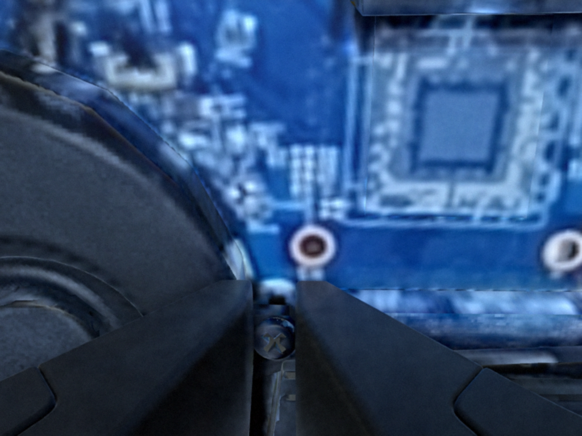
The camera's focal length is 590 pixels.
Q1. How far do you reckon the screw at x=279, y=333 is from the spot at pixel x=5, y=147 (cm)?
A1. about 4.1 cm

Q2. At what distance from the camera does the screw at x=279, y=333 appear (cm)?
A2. about 7.8 cm

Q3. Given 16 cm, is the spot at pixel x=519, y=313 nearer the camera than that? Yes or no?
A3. yes

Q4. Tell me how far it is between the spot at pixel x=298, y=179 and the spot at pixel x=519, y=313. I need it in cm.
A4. about 3.6 cm

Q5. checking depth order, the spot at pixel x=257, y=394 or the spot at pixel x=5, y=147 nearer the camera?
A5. the spot at pixel x=5, y=147

